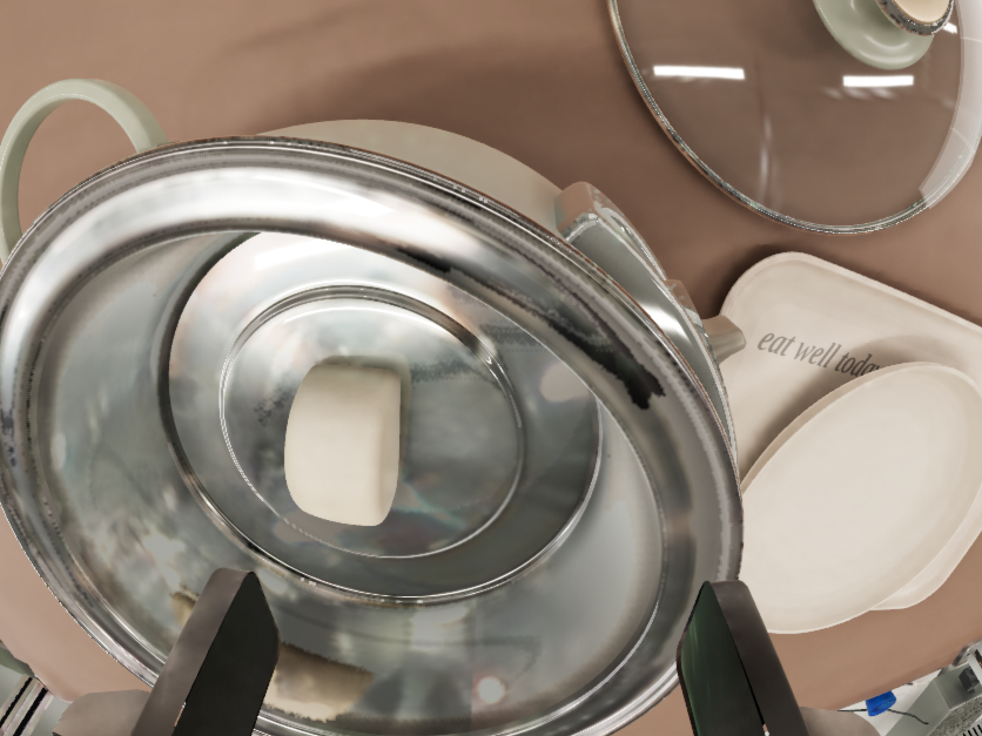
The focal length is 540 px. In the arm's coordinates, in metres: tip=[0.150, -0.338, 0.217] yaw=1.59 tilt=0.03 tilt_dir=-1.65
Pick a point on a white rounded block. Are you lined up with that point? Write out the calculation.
White rounded block: pixel (337, 407)
Spot straight below the gripper: (492, 334)
Offset right in the picture: about -0.050 m
Offset up in the picture: about -0.016 m
Picture right, in the arm's axes = (cos(yaw), sin(yaw)) = (cos(1.59), sin(1.59)) = (-0.019, 1.000)
Picture up, in the arm's axes = (-sin(yaw), cos(yaw)) = (-1.000, -0.019)
Move = offset right * picture right + offset up * picture up = -0.050 * (-0.019, 1.000) + (-0.016) * (-1.000, -0.019) = (0.017, -0.050) m
Target = tip + move = (0.150, -0.338) + (0.017, -0.050) = (0.167, -0.388) m
Length of the move = sqrt(0.017^2 + (-0.050)^2) = 0.053 m
Lined up (within 0.02 m)? 0.053 >= 0.02, so no
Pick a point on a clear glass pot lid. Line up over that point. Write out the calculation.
Clear glass pot lid: pixel (779, 56)
Spot straight below the gripper: (492, 334)
Offset right in the picture: about 0.110 m
Offset up in the picture: about 0.108 m
Picture right, in the arm's axes = (cos(yaw), sin(yaw)) = (cos(1.59), sin(1.59)) = (-0.019, 1.000)
Picture up, in the arm's axes = (-sin(yaw), cos(yaw)) = (-1.000, -0.019)
Move = offset right * picture right + offset up * picture up = 0.110 * (-0.019, 1.000) + 0.108 * (-1.000, -0.019) = (-0.110, 0.108) m
Target = tip + move = (0.150, -0.338) + (-0.110, 0.108) = (0.040, -0.230) m
Length of the move = sqrt((-0.110)^2 + 0.108^2) = 0.154 m
Already lined up (within 0.02 m)? 0.154 >= 0.02, so no
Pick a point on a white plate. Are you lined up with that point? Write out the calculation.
White plate: pixel (888, 437)
Spot straight below the gripper: (492, 334)
Offset right in the picture: about 0.229 m
Offset up in the picture: about -0.079 m
Picture right, in the arm's axes = (cos(yaw), sin(yaw)) = (cos(1.59), sin(1.59)) = (-0.019, 1.000)
Picture up, in the arm's axes = (-sin(yaw), cos(yaw)) = (-1.000, -0.019)
Move = offset right * picture right + offset up * picture up = 0.229 * (-0.019, 1.000) + (-0.079) * (-1.000, -0.019) = (0.075, 0.231) m
Target = tip + move = (0.150, -0.338) + (0.075, 0.231) = (0.225, -0.107) m
Length of the move = sqrt(0.075^2 + 0.231^2) = 0.243 m
Lined up (within 0.02 m)? 0.243 >= 0.02, so no
